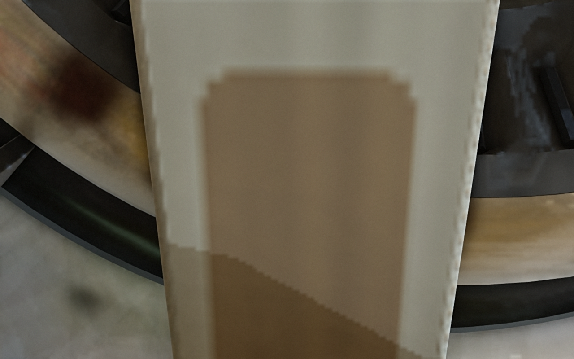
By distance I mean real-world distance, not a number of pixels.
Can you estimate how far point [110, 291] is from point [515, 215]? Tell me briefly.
roughly 0.07 meters
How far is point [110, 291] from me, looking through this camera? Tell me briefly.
Roughly 0.11 meters from the viewpoint.
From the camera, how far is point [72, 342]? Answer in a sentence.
Point [72, 342] sits about 0.11 meters away.
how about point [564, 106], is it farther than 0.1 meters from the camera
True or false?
False
